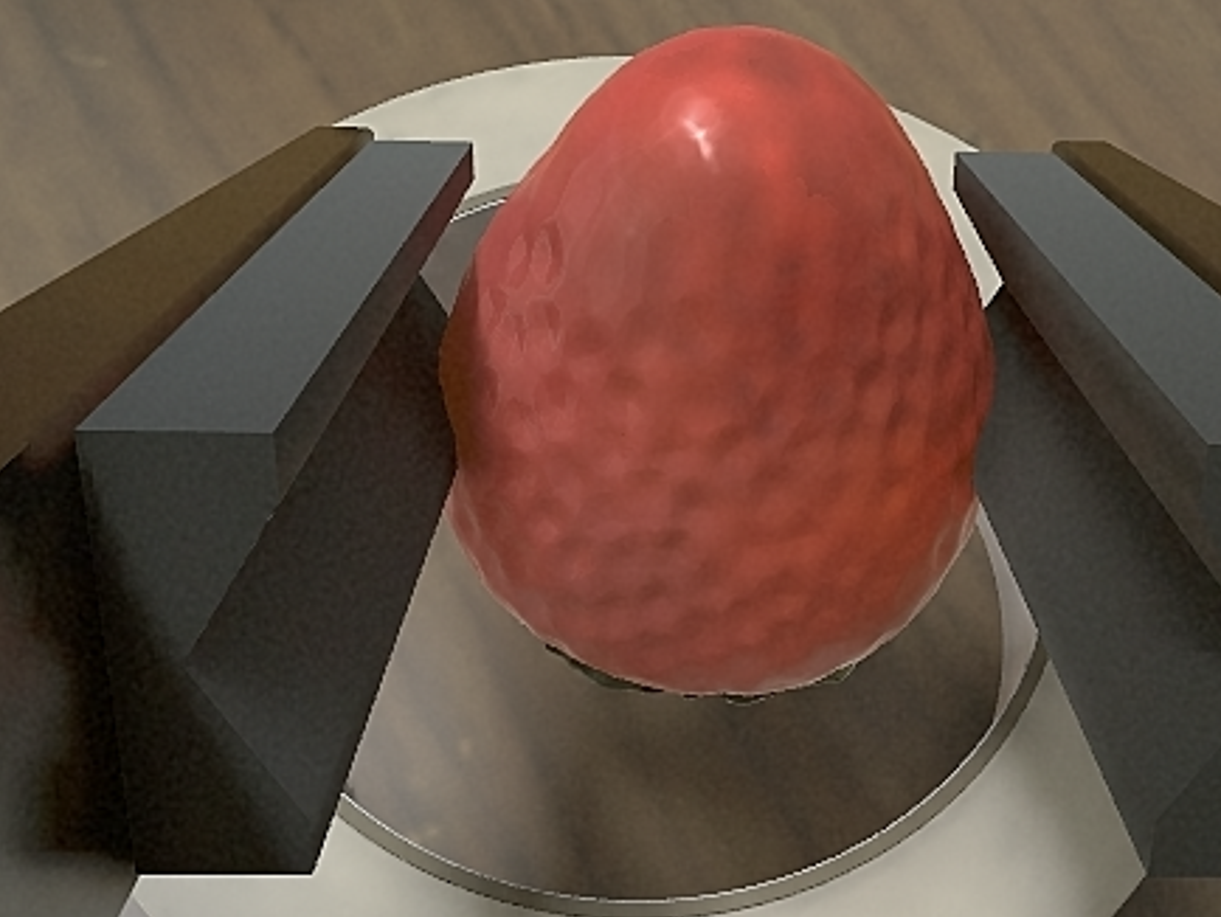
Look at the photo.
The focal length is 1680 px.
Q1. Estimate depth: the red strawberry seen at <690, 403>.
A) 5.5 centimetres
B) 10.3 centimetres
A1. B

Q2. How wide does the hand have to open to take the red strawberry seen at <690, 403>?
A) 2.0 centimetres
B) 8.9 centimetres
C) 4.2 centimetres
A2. C

